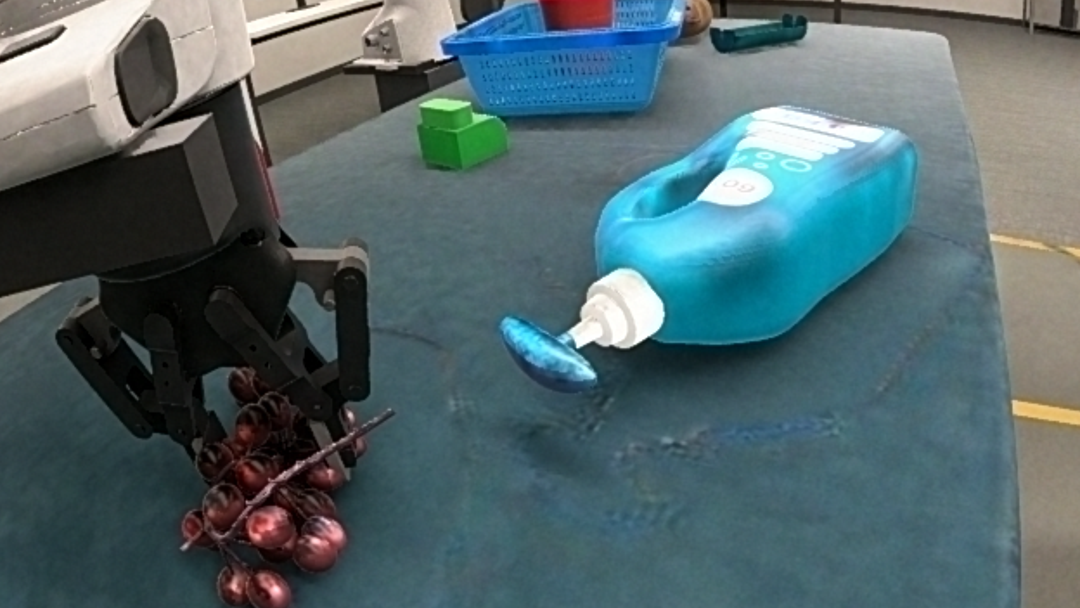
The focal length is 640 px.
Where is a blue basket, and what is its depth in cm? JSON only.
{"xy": [525, 44], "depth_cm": 63.6}
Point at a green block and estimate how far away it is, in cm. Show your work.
Position in the image: (471, 137)
Edges: (417, 134), (507, 134)
Apparent span = 507 - 417 = 90 px
True span: about 8.8 cm
Distance from the camera = focal length * true span / apparent span = 640 * 8.8 / 90 = 62.6 cm
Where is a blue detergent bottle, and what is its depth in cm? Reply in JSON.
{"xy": [803, 189], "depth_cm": 30.6}
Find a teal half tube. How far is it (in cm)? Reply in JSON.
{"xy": [724, 45], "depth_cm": 94.9}
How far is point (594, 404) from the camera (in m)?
0.290
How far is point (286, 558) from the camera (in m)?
0.208
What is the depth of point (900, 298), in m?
0.341
